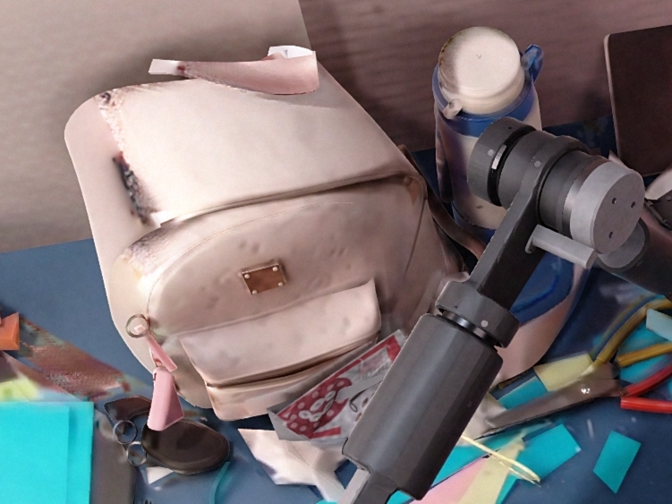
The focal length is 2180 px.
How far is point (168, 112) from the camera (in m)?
1.547
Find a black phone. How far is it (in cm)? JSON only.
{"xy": [650, 67], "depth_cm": 170.5}
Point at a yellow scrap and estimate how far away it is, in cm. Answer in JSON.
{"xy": [482, 488], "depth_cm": 163.1}
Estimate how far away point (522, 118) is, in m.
1.600
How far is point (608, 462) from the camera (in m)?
1.629
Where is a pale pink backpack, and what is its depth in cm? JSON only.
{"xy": [207, 251], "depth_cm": 152.3}
